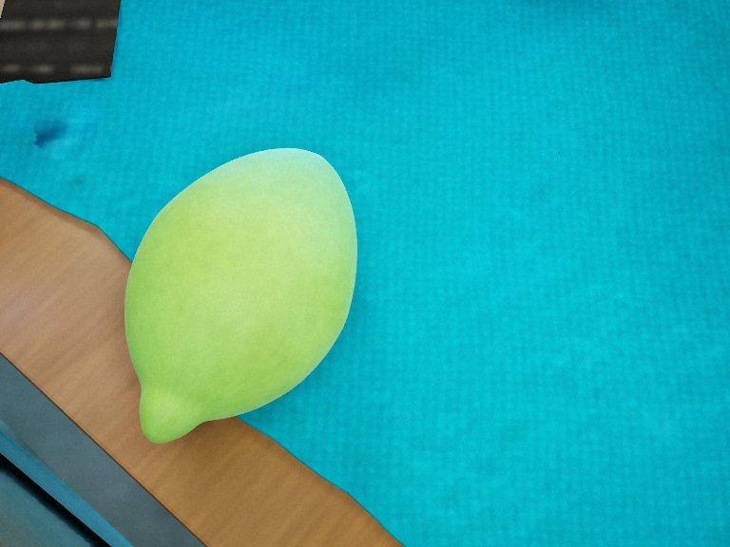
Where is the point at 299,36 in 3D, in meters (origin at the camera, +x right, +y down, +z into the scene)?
(-0.019, -0.069, 0.249)

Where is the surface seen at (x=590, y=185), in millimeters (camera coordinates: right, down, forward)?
(61, -24, 232)

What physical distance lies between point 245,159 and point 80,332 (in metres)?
0.07

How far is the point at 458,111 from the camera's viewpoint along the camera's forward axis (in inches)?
9.46

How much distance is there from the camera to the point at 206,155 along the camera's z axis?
23.1cm

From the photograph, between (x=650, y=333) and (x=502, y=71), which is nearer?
(x=650, y=333)

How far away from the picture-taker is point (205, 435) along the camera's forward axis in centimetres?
20.2

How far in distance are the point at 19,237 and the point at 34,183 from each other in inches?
0.60

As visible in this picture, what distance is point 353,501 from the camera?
19.7cm

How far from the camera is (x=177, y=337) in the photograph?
0.539ft

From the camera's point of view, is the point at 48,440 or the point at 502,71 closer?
the point at 502,71

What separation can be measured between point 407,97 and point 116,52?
0.08 metres

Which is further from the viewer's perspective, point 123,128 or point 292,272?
point 123,128

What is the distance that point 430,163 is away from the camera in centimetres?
23.3

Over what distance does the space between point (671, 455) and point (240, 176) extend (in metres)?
0.12

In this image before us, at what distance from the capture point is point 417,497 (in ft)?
0.64

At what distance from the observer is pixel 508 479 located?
0.20m
